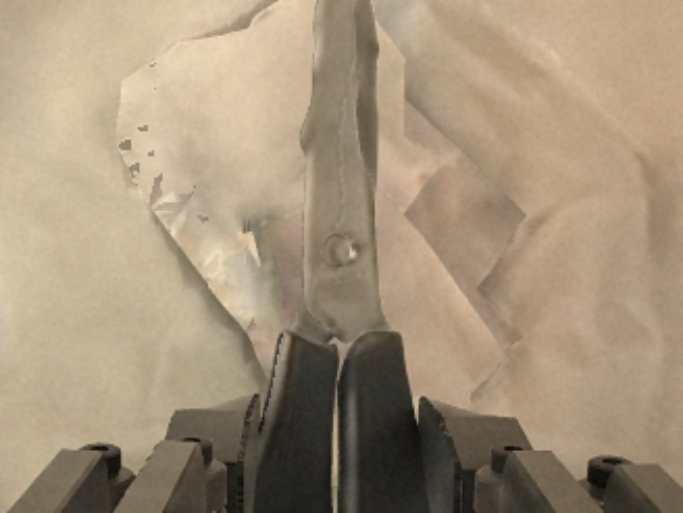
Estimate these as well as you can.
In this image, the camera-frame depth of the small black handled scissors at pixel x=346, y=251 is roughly 24 cm.
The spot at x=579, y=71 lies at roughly 31 cm from the camera.
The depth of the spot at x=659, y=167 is 30 cm.
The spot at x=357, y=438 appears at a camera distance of 24 cm.
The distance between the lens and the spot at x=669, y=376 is 30 cm.
